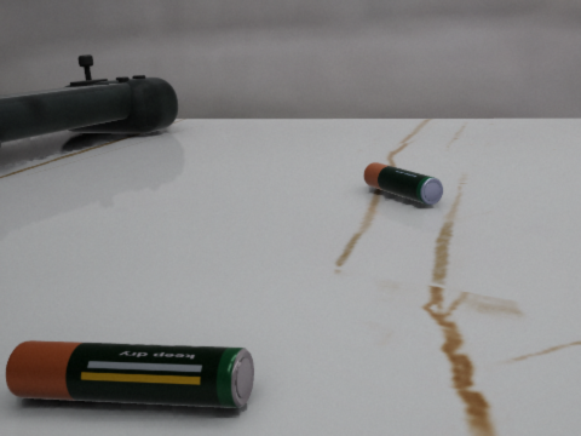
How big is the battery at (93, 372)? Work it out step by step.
Real size ~ 4.4 cm
Edge pixels: (6, 370), (253, 378)
Apparent size = sqrt((253 - 6)**2 + (378 - 370)**2) = 247 px
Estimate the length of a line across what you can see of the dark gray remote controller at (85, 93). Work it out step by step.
Real size ~ 5.5 cm
Edge pixels: (82, 55), (90, 133)
Apparent size = sqrt((90 - 82)**2 + (133 - 55)**2) = 78 px
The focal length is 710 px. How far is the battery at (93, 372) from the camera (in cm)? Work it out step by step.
Distance = focal length * real size / apparent size = 710 * 4.4 / 247 = 12.6 cm
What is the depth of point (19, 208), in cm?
28.7
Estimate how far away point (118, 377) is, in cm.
12.3
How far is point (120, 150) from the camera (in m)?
0.429
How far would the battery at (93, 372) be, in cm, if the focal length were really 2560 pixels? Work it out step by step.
Distance = focal length * real size / apparent size = 2560 * 4.4 / 247 = 45.6 cm
